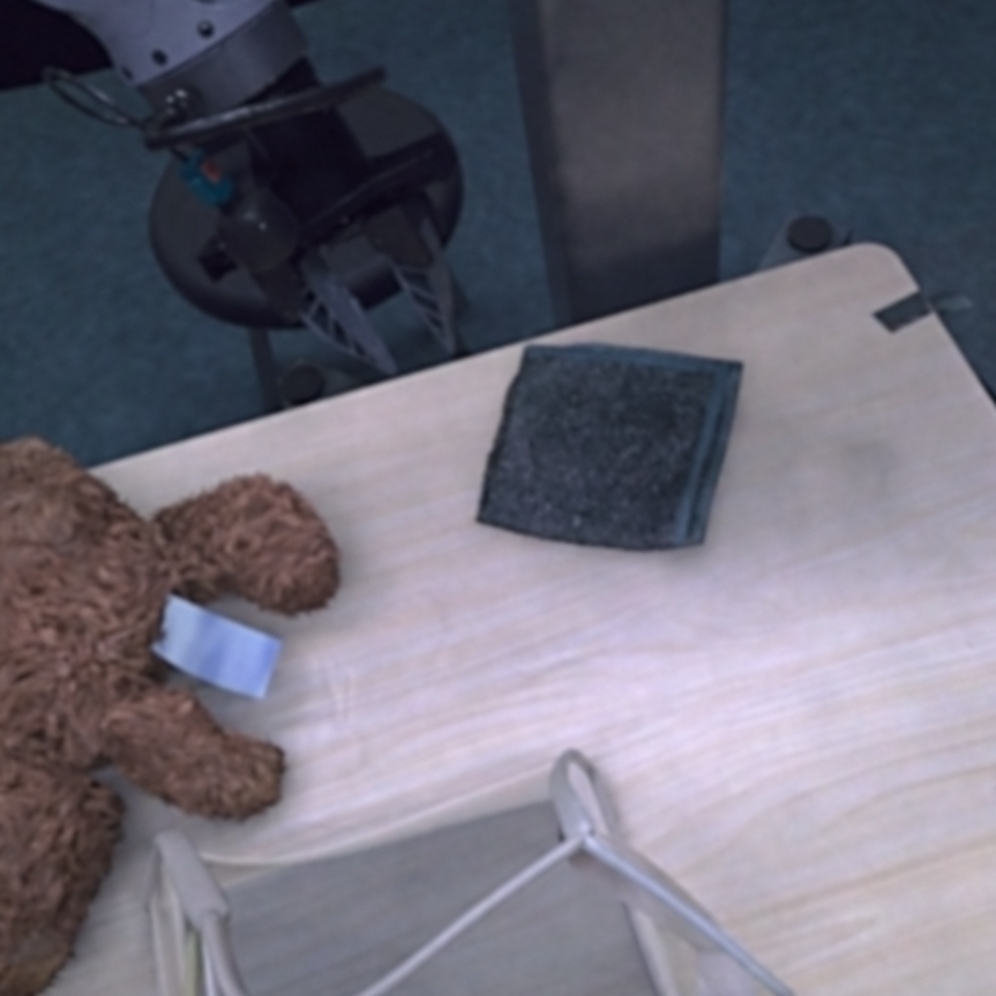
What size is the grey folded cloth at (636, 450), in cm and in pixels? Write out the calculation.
True span ≈ 14.9 cm
Opposite edges: (497, 431), (724, 462)
Span in pixels = √((724 − 497)² + (462 − 431)²) = 229 px
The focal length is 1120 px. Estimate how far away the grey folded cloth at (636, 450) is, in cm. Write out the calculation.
Depth = focal length × true span ÷ span in pixels = 1120 × 14.9 ÷ 229 = 72.9 cm
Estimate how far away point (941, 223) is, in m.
1.60
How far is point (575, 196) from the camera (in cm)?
74.3
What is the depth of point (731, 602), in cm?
65.9
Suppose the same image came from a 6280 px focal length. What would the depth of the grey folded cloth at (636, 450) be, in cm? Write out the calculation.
Depth = focal length × true span ÷ span in pixels = 6280 × 14.9 ÷ 229 = 408.6 cm
